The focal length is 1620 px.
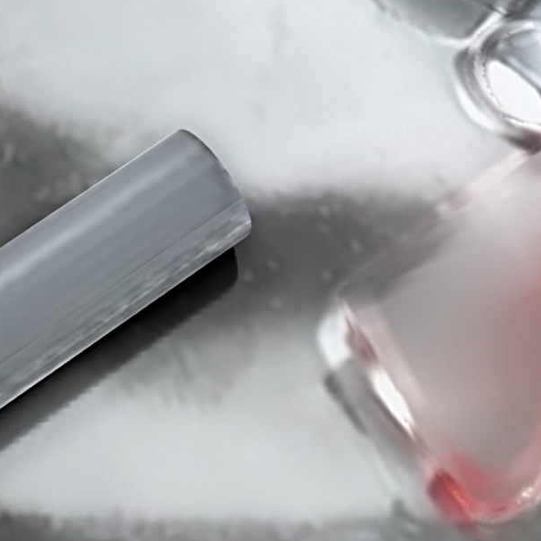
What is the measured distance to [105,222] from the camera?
0.867 ft

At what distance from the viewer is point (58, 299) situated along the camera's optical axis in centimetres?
26.0

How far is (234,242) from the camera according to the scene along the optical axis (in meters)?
0.278

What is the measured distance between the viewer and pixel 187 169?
0.883ft

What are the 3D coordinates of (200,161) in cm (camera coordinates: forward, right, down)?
(27.0, -1.2, -1.8)

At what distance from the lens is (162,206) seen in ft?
0.874

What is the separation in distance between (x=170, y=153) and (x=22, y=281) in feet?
0.110

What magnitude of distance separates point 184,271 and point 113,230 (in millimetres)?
15

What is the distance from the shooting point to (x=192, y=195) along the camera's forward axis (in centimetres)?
26.8

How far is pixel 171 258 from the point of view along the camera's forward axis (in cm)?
26.8

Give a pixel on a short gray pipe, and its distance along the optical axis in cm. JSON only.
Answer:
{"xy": [84, 249], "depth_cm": 26.2}

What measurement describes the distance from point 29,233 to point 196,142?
32 millimetres

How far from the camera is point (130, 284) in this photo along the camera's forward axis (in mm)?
265

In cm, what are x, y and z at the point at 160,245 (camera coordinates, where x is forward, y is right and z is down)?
(26.6, -1.8, -0.4)
